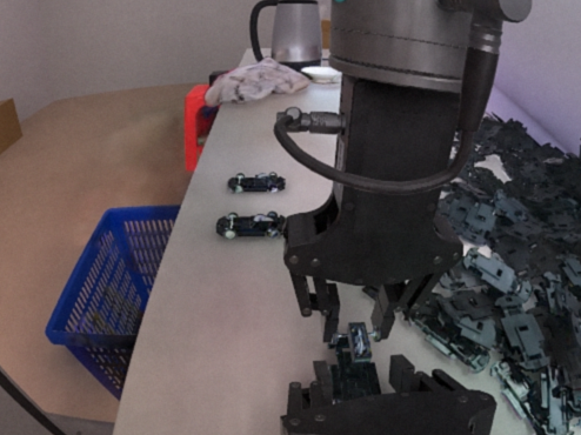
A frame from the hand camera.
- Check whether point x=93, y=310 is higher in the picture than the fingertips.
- yes
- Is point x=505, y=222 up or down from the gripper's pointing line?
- up
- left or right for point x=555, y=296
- right
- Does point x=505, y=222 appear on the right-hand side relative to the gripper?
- yes
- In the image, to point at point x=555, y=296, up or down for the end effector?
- up
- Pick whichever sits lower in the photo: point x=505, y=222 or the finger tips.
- the finger tips
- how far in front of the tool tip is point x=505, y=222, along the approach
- approximately 14.4 cm
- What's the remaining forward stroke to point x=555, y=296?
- approximately 0.9 cm
